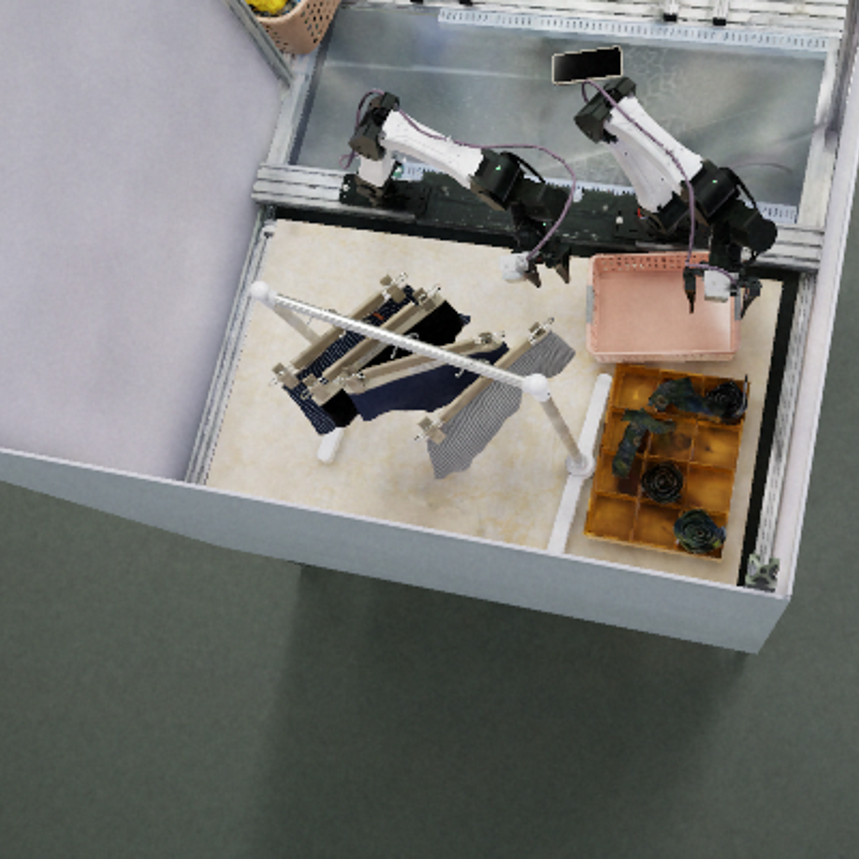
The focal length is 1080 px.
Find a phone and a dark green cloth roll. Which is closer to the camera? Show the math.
Phone: at (585, 63), depth ≈ 237.0 cm
Dark green cloth roll: at (711, 533), depth ≈ 196.7 cm
Compare the depths: 196.7 < 237.0
Answer: dark green cloth roll
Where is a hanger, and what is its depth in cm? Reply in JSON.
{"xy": [443, 415], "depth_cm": 169.8}
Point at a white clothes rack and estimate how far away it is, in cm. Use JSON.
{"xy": [585, 460], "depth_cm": 207.2}
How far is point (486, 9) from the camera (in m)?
2.41
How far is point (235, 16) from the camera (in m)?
2.20
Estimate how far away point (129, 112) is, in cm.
193.0
